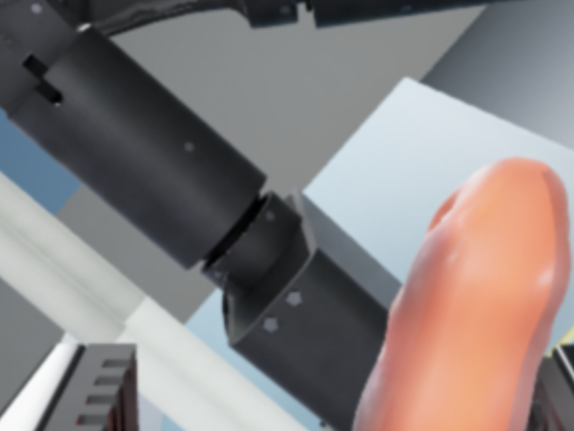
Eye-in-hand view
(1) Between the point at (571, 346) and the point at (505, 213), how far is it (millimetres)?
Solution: 30 millimetres.
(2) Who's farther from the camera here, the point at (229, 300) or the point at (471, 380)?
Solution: The point at (229, 300).
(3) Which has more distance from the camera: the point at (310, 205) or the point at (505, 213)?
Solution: The point at (310, 205).
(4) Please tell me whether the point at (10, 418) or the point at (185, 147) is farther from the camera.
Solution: The point at (185, 147).
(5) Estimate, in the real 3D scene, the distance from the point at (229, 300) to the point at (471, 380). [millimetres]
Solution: 433 millimetres.
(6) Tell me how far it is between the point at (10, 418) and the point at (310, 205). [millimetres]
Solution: 461 millimetres.
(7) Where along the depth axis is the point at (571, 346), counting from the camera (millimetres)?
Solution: 111 millimetres.
